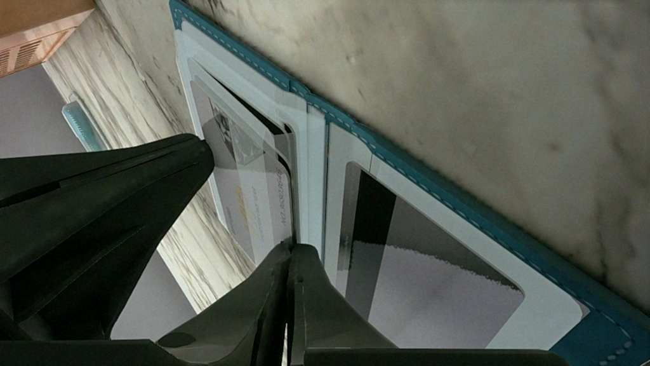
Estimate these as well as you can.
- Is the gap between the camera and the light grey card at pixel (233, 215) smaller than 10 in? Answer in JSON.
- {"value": true}
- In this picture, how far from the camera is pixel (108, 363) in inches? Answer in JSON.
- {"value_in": 1.2}
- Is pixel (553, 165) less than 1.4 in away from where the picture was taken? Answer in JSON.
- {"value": false}
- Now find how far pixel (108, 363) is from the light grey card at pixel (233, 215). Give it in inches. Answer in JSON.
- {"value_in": 5.9}
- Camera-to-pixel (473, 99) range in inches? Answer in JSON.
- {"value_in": 3.3}
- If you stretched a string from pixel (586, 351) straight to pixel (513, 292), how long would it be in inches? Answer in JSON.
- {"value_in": 0.7}
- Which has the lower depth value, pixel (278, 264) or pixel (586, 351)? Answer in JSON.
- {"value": "pixel (586, 351)"}
